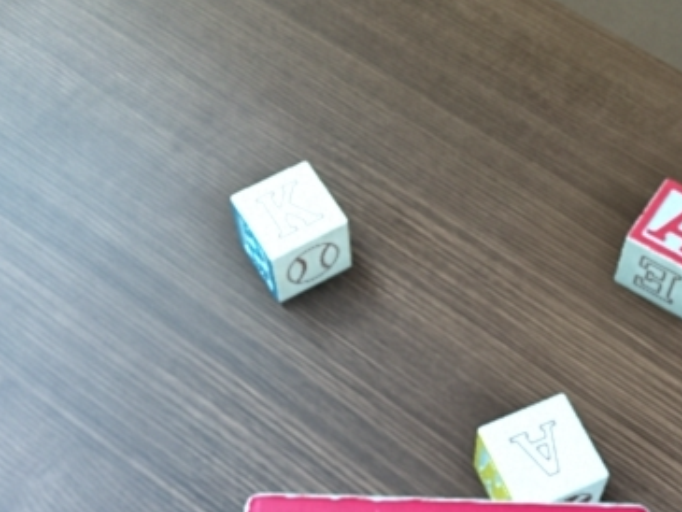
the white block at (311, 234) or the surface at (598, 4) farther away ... surface at (598, 4)
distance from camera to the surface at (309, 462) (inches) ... 15.1
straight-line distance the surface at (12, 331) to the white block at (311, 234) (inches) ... 4.5
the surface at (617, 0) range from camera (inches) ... 18.1
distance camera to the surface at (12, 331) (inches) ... 16.4
